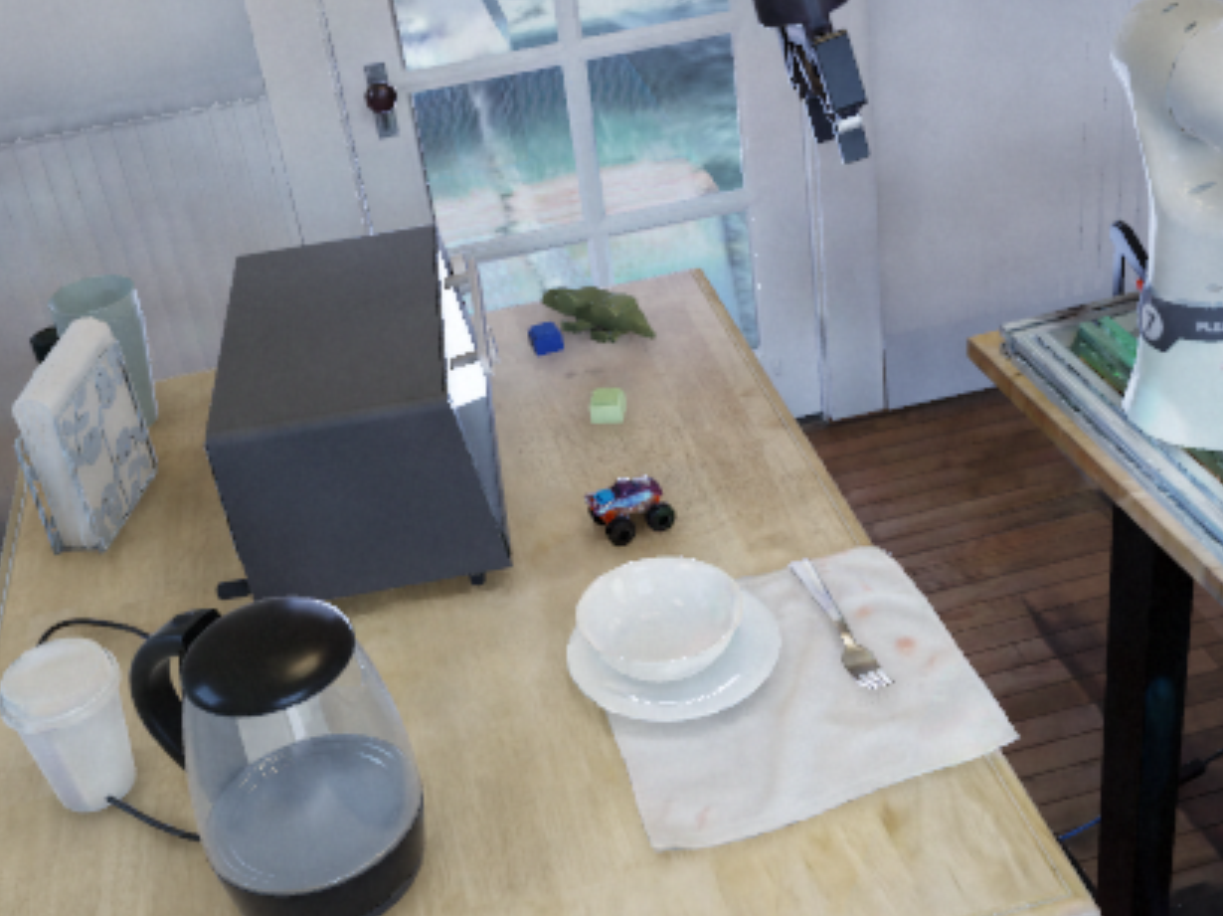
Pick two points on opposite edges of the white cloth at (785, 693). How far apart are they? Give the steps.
Physical size ≈ 28.5 cm
Edges: (620, 753), (948, 635)
Apparent size = sqrt((948 - 620)^2 + (753 - 635)^2) = 349 px
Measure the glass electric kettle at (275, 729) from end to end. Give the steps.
Physical size ≈ 23.0 cm
Edges: (219, 612), (364, 912)
Apparent size = sqrt((364 - 219)^2 + (912 - 612)^2) = 333 px
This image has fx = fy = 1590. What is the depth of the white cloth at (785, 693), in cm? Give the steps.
Depth = focal length * physical size / apparent size = 1590 * 28.5 / 349 = 129.8 cm
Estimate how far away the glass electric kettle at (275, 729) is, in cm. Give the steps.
Depth = focal length * physical size / apparent size = 1590 * 23.0 / 333 = 109.8 cm
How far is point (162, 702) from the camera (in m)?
1.157
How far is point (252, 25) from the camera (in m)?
2.623
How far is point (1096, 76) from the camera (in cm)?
303.0
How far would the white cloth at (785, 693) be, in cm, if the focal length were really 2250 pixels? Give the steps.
Depth = focal length * physical size / apparent size = 2250 * 28.5 / 349 = 183.7 cm
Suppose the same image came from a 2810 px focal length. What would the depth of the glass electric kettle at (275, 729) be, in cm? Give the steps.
Depth = focal length * physical size / apparent size = 2810 * 23.0 / 333 = 194.1 cm
